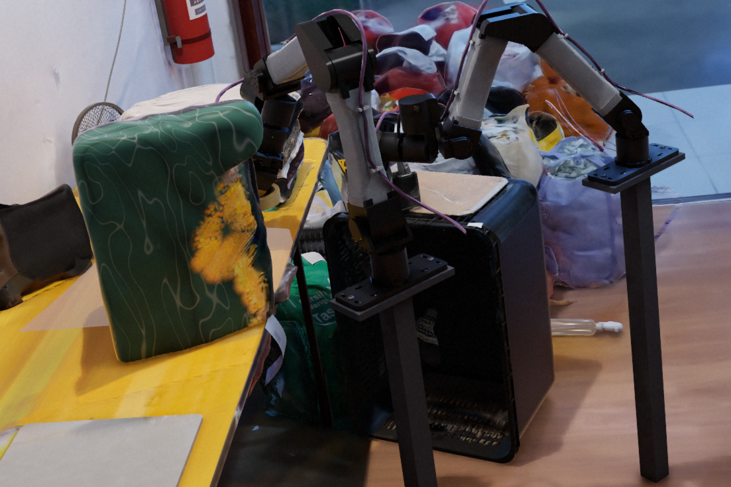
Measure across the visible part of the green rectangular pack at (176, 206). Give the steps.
Actual size: about 38.3 cm
Endpoints: (162, 110), (197, 345)
Apparent size = sqrt((197 - 162)^2 + (345 - 110)^2) = 238 px
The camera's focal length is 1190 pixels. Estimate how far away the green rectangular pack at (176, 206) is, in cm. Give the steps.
Distance = focal length * actual size / apparent size = 1190 * 38.3 / 238 = 191.5 cm
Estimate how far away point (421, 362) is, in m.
3.086
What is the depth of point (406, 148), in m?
2.249
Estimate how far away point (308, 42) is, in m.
1.919
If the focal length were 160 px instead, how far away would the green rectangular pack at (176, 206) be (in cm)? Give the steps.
Distance = focal length * actual size / apparent size = 160 * 38.3 / 238 = 25.7 cm
